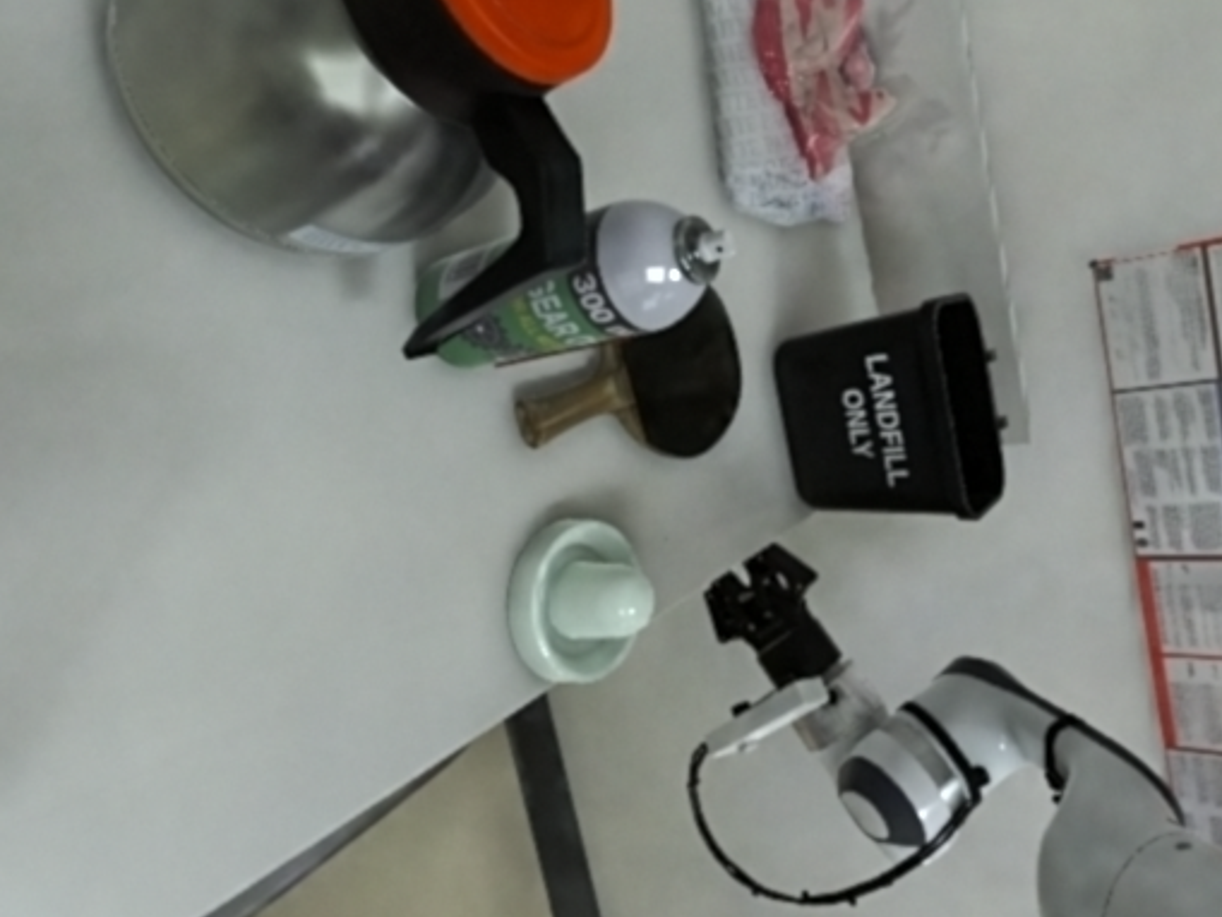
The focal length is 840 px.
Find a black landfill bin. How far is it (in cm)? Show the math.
Location: (877, 450)
Opposite edges: (785, 440), (996, 401)
Size in pixels = √((996 - 785)² + (440 - 401)²) = 215 px
Actual size ≈ 19.9 cm
Distance = focal length · actual size / size in pixels = 840 · 19.9 / 215 = 77.7 cm
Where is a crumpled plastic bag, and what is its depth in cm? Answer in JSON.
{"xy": [795, 46], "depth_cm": 74.7}
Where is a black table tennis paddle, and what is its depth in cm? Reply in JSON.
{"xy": [663, 394], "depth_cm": 62.5}
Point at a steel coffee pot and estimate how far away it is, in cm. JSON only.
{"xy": [226, 1], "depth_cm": 30.5}
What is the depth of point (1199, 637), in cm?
86.6
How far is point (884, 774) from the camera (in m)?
0.689
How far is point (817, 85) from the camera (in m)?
0.782
